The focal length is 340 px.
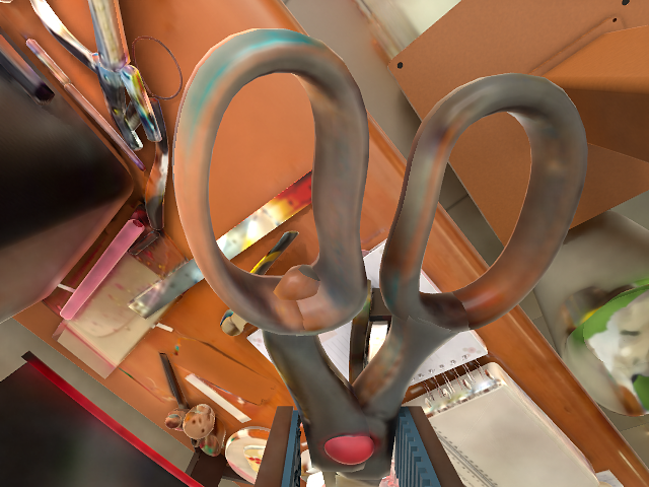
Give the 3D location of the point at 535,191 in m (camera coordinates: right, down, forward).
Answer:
(0.054, -0.013, 0.086)

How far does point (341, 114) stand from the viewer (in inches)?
2.65

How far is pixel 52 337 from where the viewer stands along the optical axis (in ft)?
1.51

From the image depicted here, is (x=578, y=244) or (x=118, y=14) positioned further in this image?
(x=578, y=244)

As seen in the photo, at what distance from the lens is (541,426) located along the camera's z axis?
0.36m

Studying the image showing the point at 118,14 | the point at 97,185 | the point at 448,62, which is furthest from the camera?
the point at 448,62

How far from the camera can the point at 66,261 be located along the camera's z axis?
1.170 ft

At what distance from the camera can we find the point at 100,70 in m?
0.28

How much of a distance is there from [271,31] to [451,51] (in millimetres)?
762

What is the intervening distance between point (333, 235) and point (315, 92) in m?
0.03

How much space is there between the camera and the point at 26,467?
12.20 inches

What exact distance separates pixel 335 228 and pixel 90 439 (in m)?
0.43

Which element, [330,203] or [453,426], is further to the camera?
[453,426]

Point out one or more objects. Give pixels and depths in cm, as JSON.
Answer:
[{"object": "scissors", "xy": [284, 304], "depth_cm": 8.9}, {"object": "white ring bound planner", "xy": [442, 362], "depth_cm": 35.8}, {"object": "long ruler", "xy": [296, 200], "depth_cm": 32.0}, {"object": "metallic pliers", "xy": [111, 23], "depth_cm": 25.3}]

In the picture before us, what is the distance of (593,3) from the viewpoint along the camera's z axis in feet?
2.03

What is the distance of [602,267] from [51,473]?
0.90 metres

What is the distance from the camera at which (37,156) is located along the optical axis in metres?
0.26

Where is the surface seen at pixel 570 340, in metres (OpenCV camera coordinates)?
(0.488, 0.192, 0.670)
